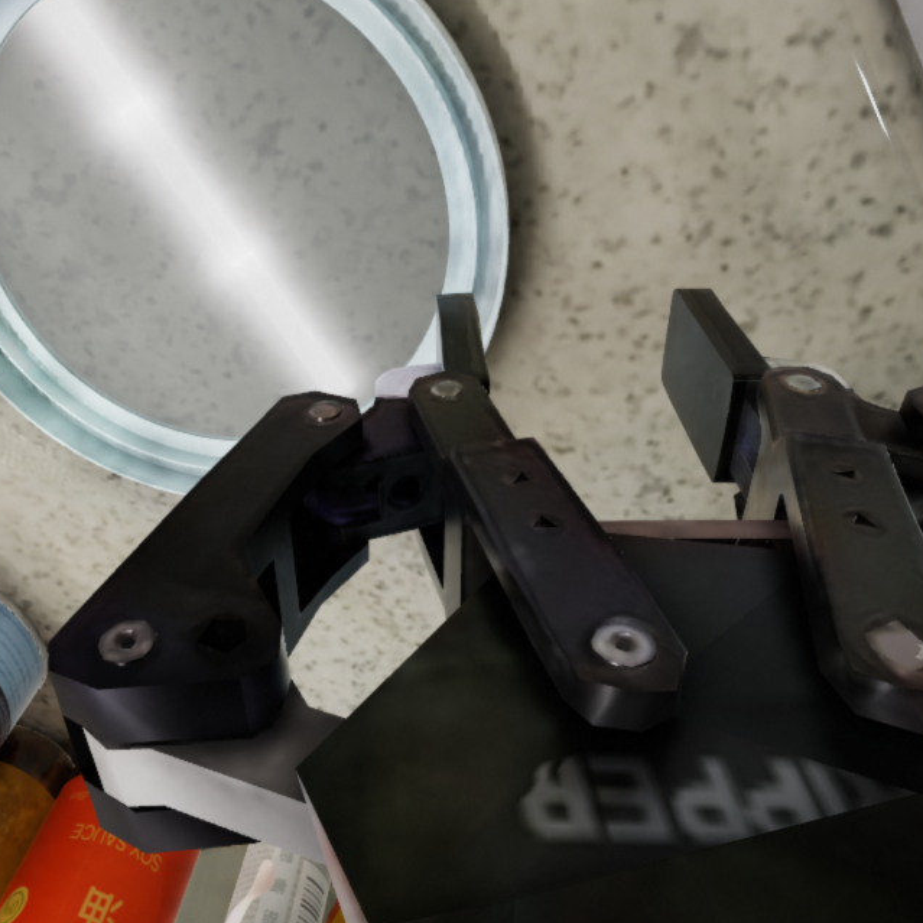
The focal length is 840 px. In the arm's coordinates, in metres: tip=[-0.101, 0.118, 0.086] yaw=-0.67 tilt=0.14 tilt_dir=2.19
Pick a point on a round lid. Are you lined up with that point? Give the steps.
Round lid: at (155, 182)
Spot straight below the gripper: (558, 218)
Offset right in the image ≈ -0.121 m
Offset up in the image ≈ 0.010 m
Image right, in the arm's axes = (cos(yaw), sin(yaw)) = (cos(-0.67), sin(-0.67)) = (0.784, -0.621)
Image up, in the arm's axes = (-sin(yaw), cos(yaw)) = (0.621, 0.784)
Move = offset right × image right + offset up × image up = -0.121 × (0.784, -0.621) + 0.010 × (0.621, 0.784) = (-0.089, 0.083) m
Goal = tip + move = (-0.101, 0.118) + (-0.089, 0.083) = (-0.190, 0.201) m
Length of the move = √((-0.089)² + 0.083²) = 0.122 m
Lined up (within 0.02 m)? 0.122 ≥ 0.02, so no
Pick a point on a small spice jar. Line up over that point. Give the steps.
Small spice jar: at (259, 915)
Spot straight below the gripper: (558, 218)
Offset right in the image ≈ -0.096 m
Offset up in the image ≈ -0.254 m
Image right, in the arm's axes = (cos(yaw), sin(yaw)) = (cos(-0.67), sin(-0.67)) = (0.784, -0.621)
Image up, in the arm's axes = (-sin(yaw), cos(yaw)) = (0.621, 0.784)
Move = offset right × image right + offset up × image up = -0.096 × (0.784, -0.621) + (-0.254) × (0.621, 0.784) = (-0.233, -0.140) m
Goal = tip + move = (-0.101, 0.118) + (-0.233, -0.140) = (-0.334, -0.022) m
Length of the move = √((-0.233)² + (-0.140)²) = 0.272 m
Lined up already (within 0.02 m)? 0.272 ≥ 0.02, so no
